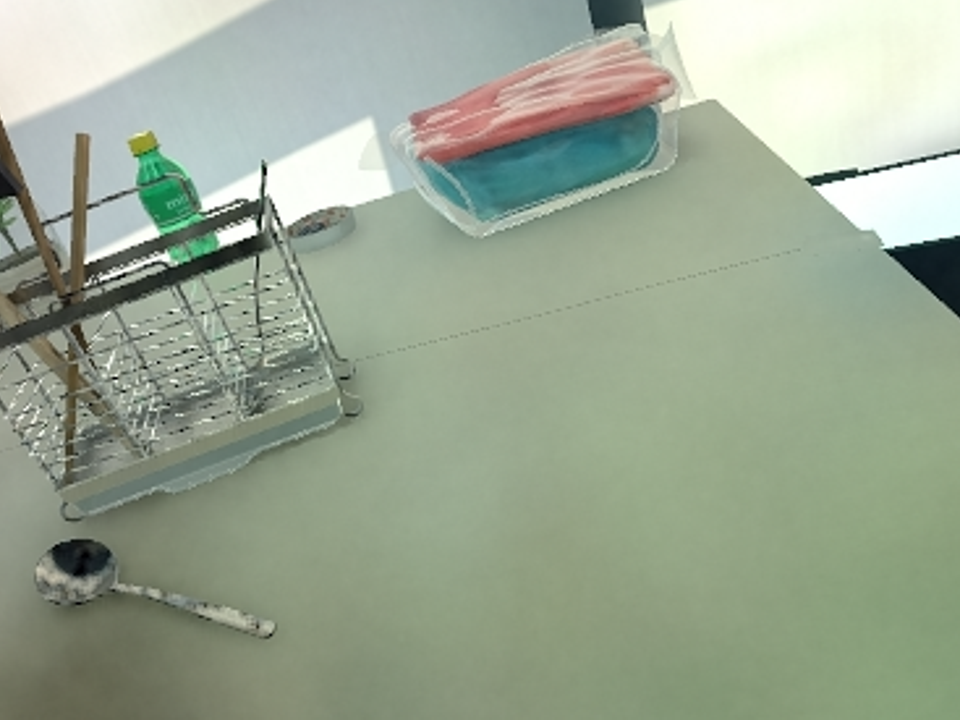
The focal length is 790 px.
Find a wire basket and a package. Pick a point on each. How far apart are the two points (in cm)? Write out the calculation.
Wire basket: pixel (100, 485), depth ~ 51.7 cm
Package: pixel (563, 129), depth ~ 68.6 cm
Gap in the image plane ~ 43.9 cm
Depth gap = 68.6 - 51.7 = 16.9 cm
Straight-line distance = sqrt(gap in the image plane**2 + depth gap**2) = sqrt(43.9**2 + 16.9**2) = 47.0 cm
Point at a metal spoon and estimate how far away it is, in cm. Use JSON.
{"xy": [77, 561], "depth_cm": 48.1}
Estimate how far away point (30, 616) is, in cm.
46.6
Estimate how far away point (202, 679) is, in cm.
37.8
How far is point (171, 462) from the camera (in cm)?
51.8
